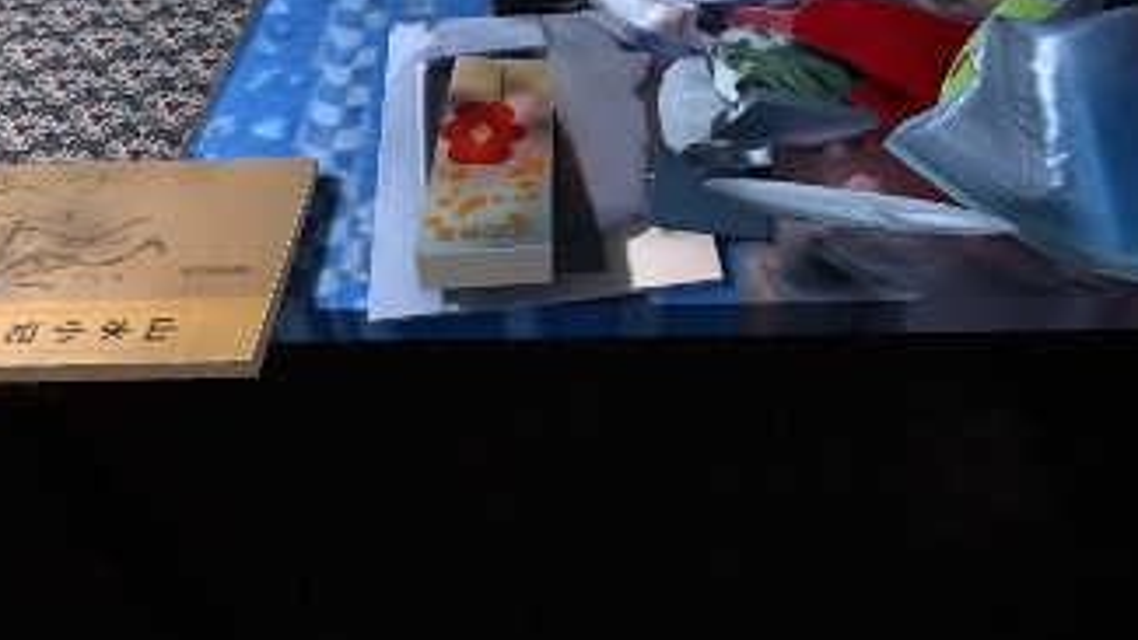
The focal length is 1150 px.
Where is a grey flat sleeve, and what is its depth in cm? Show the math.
Location: (614, 89)
Opposite edges: (561, 131), (647, 122)
Size in pixels = sqrt((647 - 561)^2 + (131 - 122)^2) = 86 px
Physical size ≈ 5.7 cm
Depth = focal length * physical size / size in pixels = 1150 * 5.7 / 86 = 76.2 cm
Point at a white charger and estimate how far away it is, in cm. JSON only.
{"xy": [614, 1], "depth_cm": 82.4}
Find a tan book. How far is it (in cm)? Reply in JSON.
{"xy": [194, 271], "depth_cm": 67.1}
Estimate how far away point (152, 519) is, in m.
0.834
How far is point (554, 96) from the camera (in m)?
0.753
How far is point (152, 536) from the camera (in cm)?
83.5
